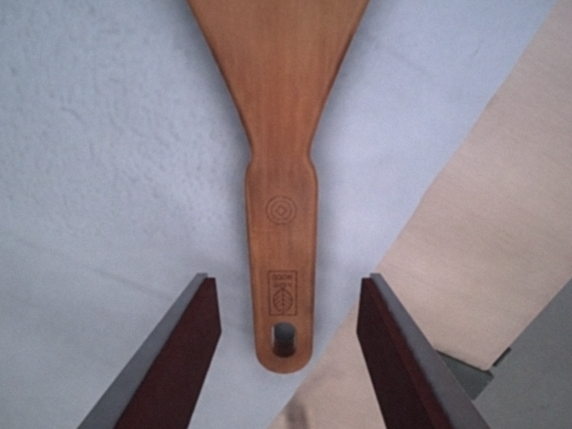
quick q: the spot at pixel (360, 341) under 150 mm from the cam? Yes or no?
Yes

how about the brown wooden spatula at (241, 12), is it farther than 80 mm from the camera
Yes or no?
No

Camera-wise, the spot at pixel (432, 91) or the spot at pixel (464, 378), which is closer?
The spot at pixel (432, 91)

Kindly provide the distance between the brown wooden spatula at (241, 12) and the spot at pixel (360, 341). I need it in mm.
104 mm

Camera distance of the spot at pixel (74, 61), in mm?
77 mm

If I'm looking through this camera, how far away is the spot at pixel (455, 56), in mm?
73 mm

